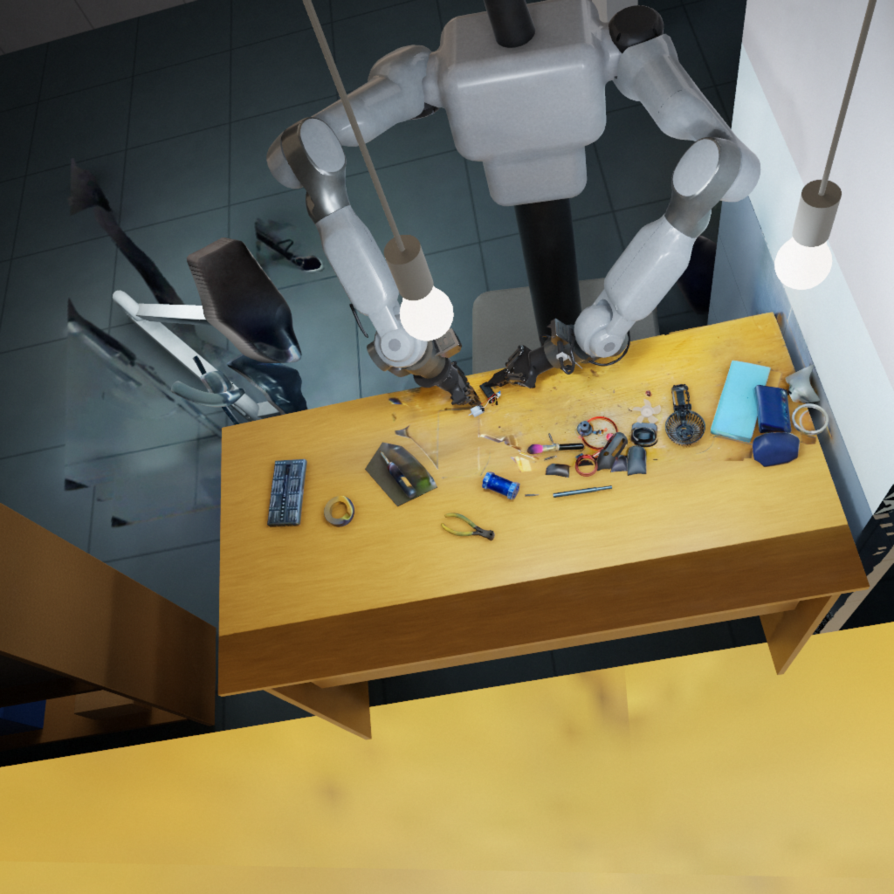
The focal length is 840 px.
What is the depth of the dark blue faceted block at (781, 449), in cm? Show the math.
True size ≈ 8.3 cm
Edge pixels: (752, 449), (798, 449)
Apparent size = 798 - 752 = 46 px
Distance = focal length * true size / apparent size = 840 * 8.3 / 46 = 151.6 cm
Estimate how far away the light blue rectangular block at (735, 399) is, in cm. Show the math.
True size ≈ 6.9 cm
Edge pixels: (721, 395), (756, 405)
Apparent size = sqrt((756 - 721)^2 + (405 - 395)^2) = 36 px
Distance = focal length * true size / apparent size = 840 * 6.9 / 36 = 161.0 cm
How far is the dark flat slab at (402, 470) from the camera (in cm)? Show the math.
True size ≈ 9.4 cm
Edge pixels: (382, 488), (416, 459)
Apparent size = sqrt((416 - 382)^2 + (488 - 459)^2) = 45 px
Distance = focal length * true size / apparent size = 840 * 9.4 / 45 = 175.5 cm
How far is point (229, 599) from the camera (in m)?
1.708
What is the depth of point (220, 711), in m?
2.518
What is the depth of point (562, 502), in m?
1.655
